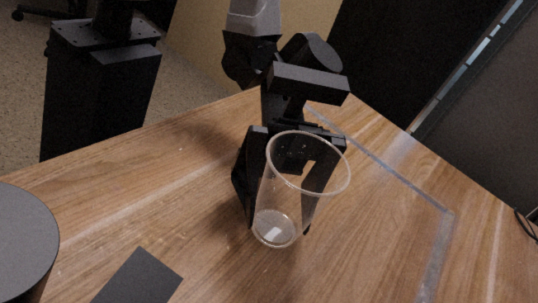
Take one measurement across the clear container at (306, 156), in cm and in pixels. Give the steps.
Real span: about 7.9 cm
Edge pixels: (266, 163), (318, 213)
Apparent span = sqrt((318 - 266)^2 + (213 - 163)^2) = 72 px
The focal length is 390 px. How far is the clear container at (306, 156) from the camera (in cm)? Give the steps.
Distance = focal length * real span / apparent span = 390 * 7.9 / 72 = 42.8 cm
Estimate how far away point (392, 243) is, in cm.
62.1
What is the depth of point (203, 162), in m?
0.577
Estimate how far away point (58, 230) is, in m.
0.169
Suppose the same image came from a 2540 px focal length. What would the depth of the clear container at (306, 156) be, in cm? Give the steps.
Distance = focal length * real span / apparent span = 2540 * 7.9 / 72 = 278.7 cm
